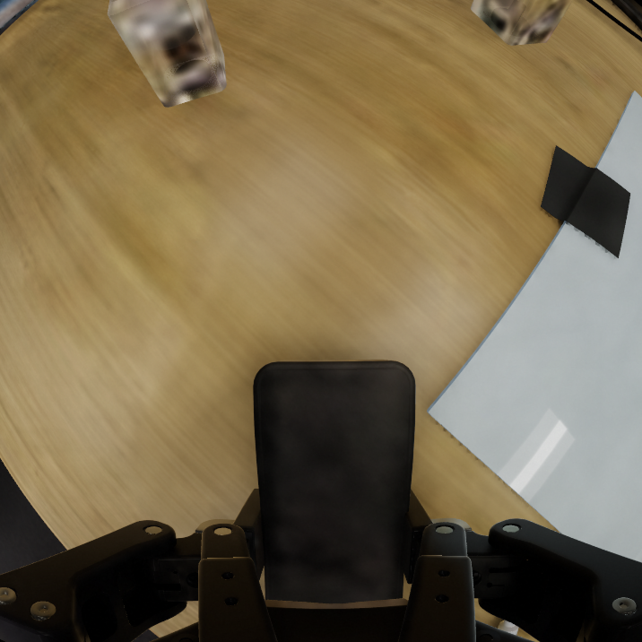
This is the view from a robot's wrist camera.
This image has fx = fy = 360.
Which is at a greater distance from the camera, the black rounded block at [355, 547] or the black tape at [594, 208]? -> Ranking the black rounded block at [355, 547] and the black tape at [594, 208] by depth, the farther comes out as the black tape.
The small blotchy block at [142, 9] is how far from the camera (millimetres)? -> Measured from the camera, the small blotchy block at [142, 9] is 95 millimeters away.
Find the distance between pixel [487, 27] and the camera. In millimetres, please. -> The depth of pixel [487, 27] is 169 millimeters.
I'd like the distance from the camera to pixel [540, 171]. In millimetres, please. -> In this image, the depth of pixel [540, 171] is roughly 155 millimeters.
What depth does the camera see pixel [248, 47] at (millimetres)? -> The camera is separated from pixel [248, 47] by 169 millimeters.
Let me check the distance from the black rounded block at [355, 547] to the black tape at [594, 208]. In millimetres, please. -> The black tape at [594, 208] lies at a distance from the black rounded block at [355, 547] of about 198 millimeters.
What's the z-distance of pixel [197, 323] from the camera (millimetres)? -> The z-distance from the camera to pixel [197, 323] is 150 millimeters.
What's the z-distance of pixel [47, 304] from the camera (millimetres)? -> The z-distance from the camera to pixel [47, 304] is 154 millimeters.
